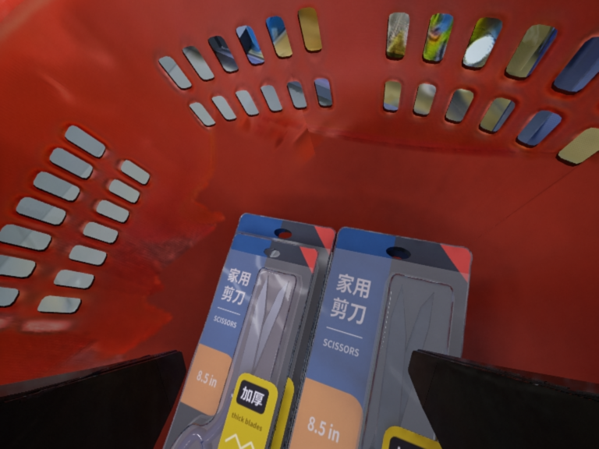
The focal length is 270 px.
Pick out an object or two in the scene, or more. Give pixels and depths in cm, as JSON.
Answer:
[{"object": "scissors packet", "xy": [251, 313], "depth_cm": 20.5}]

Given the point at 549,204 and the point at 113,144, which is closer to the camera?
the point at 549,204

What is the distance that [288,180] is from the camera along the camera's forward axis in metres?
0.28

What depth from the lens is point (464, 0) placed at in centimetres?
10.8

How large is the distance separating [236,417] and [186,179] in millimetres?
195

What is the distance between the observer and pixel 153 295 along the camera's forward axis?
23.4 cm

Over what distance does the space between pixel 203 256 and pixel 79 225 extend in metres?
0.12

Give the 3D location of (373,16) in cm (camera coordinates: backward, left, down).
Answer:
(-12.8, -3.6, -10.0)

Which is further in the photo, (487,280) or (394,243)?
(487,280)

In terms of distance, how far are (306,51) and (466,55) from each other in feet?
1.15

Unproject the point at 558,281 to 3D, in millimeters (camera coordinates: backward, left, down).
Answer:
(-164, -160, 35)

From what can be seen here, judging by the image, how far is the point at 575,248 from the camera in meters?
0.15

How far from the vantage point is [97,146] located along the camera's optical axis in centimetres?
67.6

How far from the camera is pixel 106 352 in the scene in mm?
206

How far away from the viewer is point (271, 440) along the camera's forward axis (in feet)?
0.60

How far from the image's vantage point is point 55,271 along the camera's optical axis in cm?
16.9

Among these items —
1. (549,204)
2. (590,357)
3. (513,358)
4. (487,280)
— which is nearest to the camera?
(590,357)

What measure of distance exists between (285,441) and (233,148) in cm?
23.4
